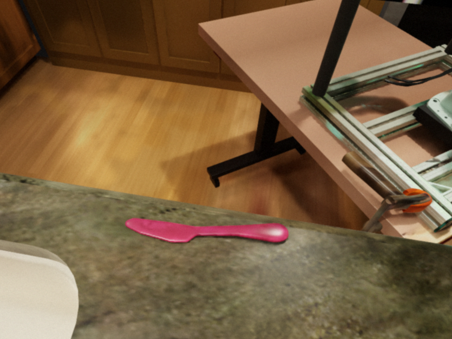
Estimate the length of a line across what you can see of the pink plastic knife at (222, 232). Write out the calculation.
True size ≈ 16.3 cm
Opposite edges: (130, 229), (288, 235)
Apparent size = √((288 - 130)² + (235 - 229)²) = 158 px
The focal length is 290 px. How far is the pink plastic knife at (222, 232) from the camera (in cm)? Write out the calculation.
Distance = focal length × true size / apparent size = 290 × 16.3 / 158 = 29.9 cm
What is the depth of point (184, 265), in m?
0.286
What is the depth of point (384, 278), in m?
0.283
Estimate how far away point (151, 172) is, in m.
1.541
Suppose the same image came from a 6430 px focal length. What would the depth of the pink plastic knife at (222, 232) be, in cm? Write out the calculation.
Distance = focal length × true size / apparent size = 6430 × 16.3 / 158 = 663.3 cm
